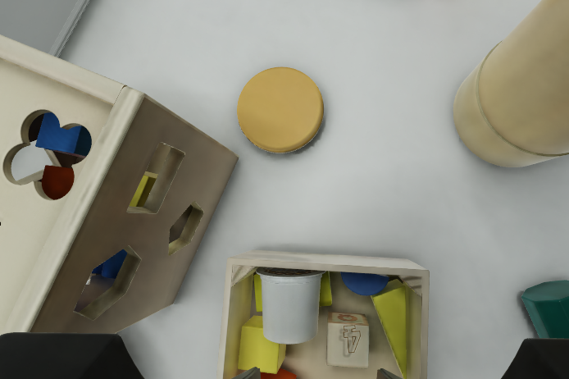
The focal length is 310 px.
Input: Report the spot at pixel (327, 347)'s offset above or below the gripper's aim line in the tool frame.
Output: down by 2.2 inches
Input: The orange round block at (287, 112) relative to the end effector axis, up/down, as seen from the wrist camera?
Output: up by 3.8 inches
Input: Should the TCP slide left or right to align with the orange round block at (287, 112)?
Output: left
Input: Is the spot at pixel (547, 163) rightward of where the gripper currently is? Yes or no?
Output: yes
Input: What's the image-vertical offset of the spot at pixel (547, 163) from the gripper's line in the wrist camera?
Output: up by 2.3 inches
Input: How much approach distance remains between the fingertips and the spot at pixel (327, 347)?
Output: 2.6 inches
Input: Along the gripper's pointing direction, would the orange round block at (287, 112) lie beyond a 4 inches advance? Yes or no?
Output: yes
